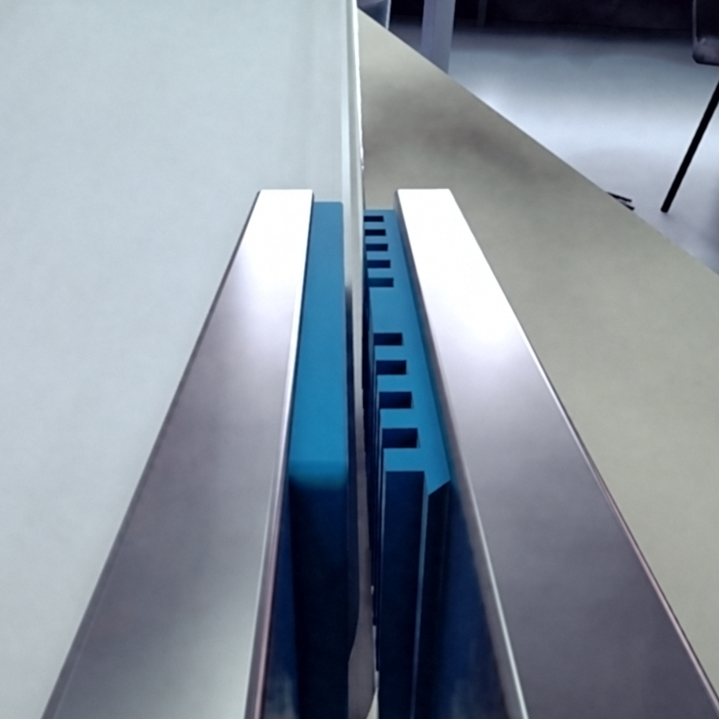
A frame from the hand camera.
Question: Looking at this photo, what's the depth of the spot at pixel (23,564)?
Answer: About 76 mm.

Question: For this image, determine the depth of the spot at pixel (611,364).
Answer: About 220 mm.

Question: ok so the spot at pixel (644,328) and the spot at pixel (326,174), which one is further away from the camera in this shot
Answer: The spot at pixel (644,328).

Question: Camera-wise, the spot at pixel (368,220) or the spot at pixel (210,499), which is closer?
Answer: The spot at pixel (210,499).

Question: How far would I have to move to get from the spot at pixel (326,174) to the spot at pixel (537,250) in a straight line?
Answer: About 158 mm.

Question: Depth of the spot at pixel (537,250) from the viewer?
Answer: About 267 mm.

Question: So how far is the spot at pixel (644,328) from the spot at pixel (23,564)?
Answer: About 200 mm.

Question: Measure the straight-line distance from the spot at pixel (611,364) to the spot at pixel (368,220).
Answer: About 161 mm.

